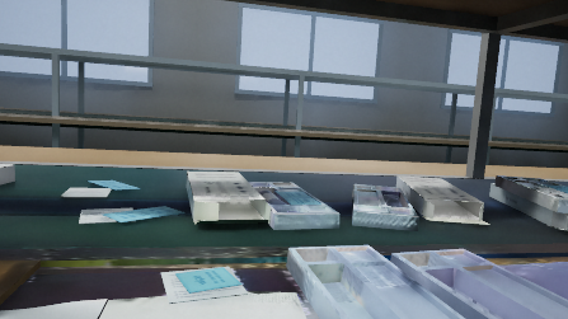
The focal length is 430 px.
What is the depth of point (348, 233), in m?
0.618
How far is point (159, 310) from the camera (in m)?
0.358
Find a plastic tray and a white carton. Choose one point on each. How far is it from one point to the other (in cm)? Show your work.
Plastic tray: pixel (369, 205), depth ~ 70.4 cm
White carton: pixel (433, 195), depth ~ 78.4 cm
Offset in the image plane ~ 13.0 cm
Depth offset = 78.4 - 70.4 = 8.0 cm
Straight-line distance = sqrt(offset in the image plane**2 + depth offset**2) = sqrt(13.0**2 + 8.0**2) = 15.3 cm
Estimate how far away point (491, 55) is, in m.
1.241
